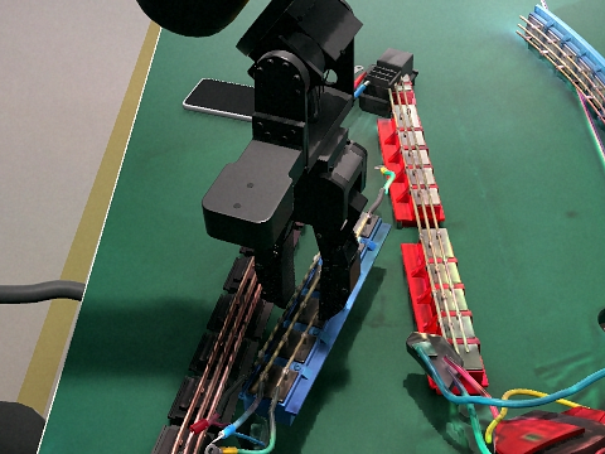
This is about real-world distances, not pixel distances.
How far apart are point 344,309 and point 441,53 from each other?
59.8 centimetres

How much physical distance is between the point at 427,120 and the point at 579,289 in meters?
0.333

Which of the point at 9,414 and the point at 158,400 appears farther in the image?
the point at 9,414

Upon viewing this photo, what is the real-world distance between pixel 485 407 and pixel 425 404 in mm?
54

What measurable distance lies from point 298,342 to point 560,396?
21.8 centimetres

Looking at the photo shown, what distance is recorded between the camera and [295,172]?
1.912ft

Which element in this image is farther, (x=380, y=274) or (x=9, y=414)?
(x=9, y=414)

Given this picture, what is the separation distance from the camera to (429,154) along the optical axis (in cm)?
106.5

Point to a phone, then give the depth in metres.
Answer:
(217, 92), 1.157 metres

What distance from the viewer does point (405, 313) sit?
0.862m

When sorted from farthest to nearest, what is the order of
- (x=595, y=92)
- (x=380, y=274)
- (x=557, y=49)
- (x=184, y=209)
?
(x=557, y=49), (x=595, y=92), (x=184, y=209), (x=380, y=274)

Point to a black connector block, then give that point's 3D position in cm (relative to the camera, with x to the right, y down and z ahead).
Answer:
(400,64), at (12.7, -21.1, 112.6)

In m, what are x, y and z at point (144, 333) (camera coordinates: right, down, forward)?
(-0.154, 0.103, 0.842)

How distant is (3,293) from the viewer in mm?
1080

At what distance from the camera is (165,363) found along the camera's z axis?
32.03 inches

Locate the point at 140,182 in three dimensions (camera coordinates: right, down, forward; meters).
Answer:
(-0.191, -0.053, 1.024)

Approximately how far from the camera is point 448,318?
0.804 meters

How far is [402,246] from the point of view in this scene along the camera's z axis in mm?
914

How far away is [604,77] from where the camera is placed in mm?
1120

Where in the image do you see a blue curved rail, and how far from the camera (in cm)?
[555,42], 120.6 cm
